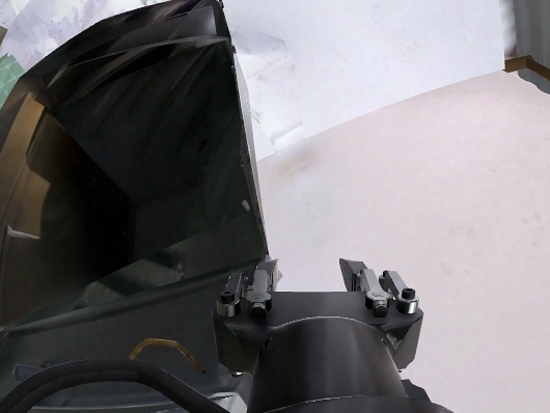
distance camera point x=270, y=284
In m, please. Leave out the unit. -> 0.171
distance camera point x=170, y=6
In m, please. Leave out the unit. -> 0.513
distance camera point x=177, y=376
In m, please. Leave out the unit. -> 0.207
